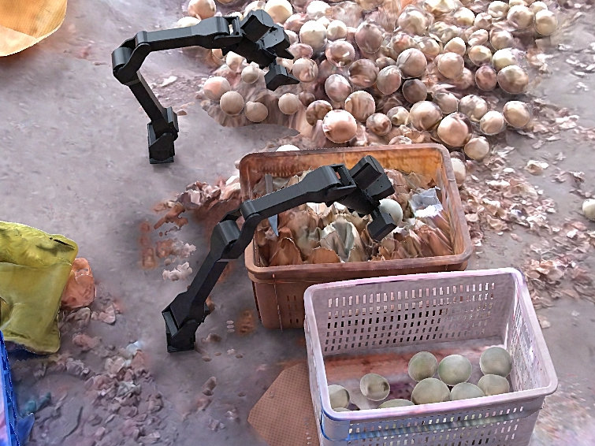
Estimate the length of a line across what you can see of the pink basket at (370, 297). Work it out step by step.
Real span ≈ 54.3 cm
Edge pixels: (309, 379), (550, 357)
Apparent span = √((550 − 309)² + (379 − 357)²) = 242 px
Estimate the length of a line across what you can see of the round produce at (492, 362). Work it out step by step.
Real span ≈ 7.5 cm
Edge pixels: (480, 362), (511, 362)
Apparent span = 511 − 480 = 31 px
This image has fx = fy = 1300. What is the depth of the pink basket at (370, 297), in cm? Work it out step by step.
Distance = focal length × real span / apparent span = 1300 × 54.3 / 242 = 291.7 cm
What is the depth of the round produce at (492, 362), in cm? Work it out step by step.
Distance = focal length × real span / apparent span = 1300 × 7.5 / 31 = 314.5 cm
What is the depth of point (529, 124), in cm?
373.1
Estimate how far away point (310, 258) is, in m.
3.115
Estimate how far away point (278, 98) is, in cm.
361.1
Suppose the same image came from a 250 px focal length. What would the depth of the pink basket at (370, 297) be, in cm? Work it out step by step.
Distance = focal length × real span / apparent span = 250 × 54.3 / 242 = 56.1 cm
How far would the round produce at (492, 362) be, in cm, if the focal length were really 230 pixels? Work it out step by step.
Distance = focal length × real span / apparent span = 230 × 7.5 / 31 = 55.6 cm
